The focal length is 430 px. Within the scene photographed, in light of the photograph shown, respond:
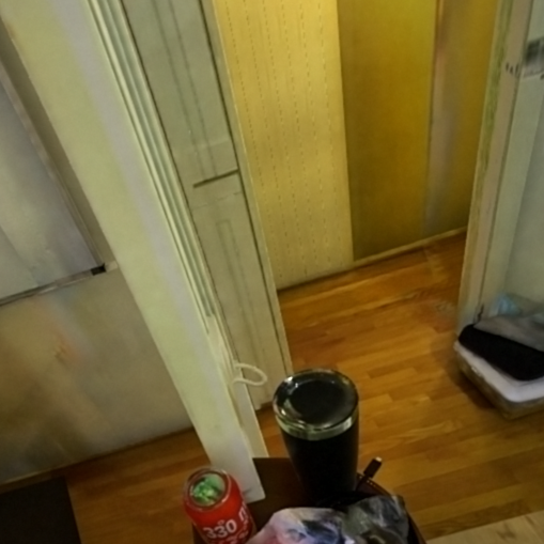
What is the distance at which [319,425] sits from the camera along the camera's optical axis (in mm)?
413

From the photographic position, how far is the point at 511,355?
1.80m

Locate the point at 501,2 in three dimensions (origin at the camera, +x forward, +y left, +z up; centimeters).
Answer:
(156.6, -63.9, 71.7)

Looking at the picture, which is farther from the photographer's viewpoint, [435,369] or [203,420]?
[435,369]

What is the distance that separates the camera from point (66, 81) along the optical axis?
0.28 metres

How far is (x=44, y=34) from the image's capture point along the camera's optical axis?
27.1 cm

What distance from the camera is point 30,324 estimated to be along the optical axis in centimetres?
150.8

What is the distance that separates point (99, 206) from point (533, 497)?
1.74 metres

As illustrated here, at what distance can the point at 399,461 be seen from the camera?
163.7 centimetres

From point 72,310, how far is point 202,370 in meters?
1.32

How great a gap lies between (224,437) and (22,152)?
116.8 centimetres

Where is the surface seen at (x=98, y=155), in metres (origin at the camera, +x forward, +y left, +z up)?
(0.303, 0.119, 0.070)

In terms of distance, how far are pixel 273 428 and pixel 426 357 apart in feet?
2.67

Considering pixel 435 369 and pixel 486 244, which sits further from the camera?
pixel 435 369

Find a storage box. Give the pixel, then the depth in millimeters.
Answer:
(541, 404), 1705 millimeters

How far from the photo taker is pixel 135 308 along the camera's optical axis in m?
1.59

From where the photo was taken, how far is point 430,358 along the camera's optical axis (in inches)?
82.38
